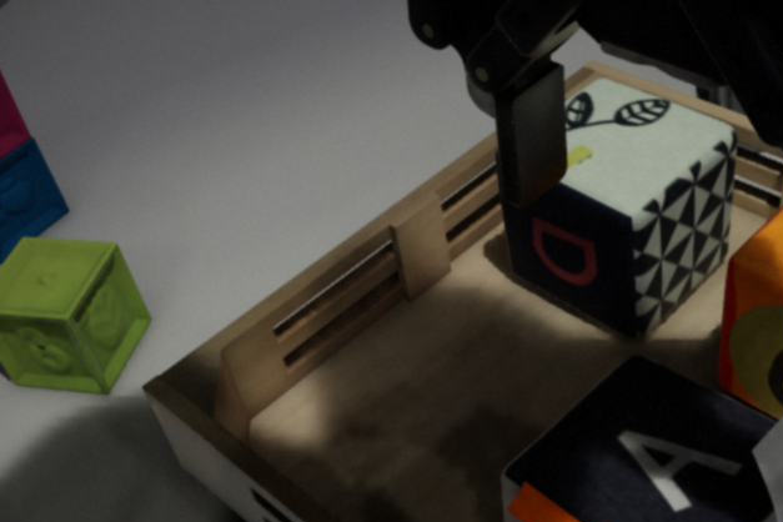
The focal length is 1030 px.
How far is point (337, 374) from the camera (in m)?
0.491
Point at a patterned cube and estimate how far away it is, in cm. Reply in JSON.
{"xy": [612, 201], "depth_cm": 43.2}
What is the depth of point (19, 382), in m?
0.517
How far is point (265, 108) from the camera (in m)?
0.669
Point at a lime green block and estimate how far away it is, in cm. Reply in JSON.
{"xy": [31, 330], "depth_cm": 48.5}
